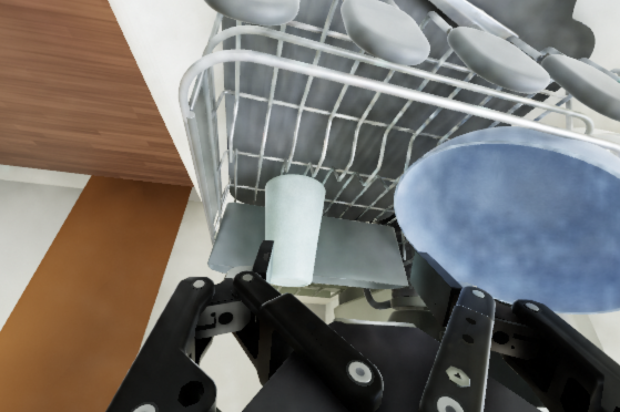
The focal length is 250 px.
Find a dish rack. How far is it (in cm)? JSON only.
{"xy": [367, 82], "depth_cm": 13.4}
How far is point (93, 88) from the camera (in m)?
1.45
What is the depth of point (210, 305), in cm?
9.6
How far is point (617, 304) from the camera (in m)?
0.18
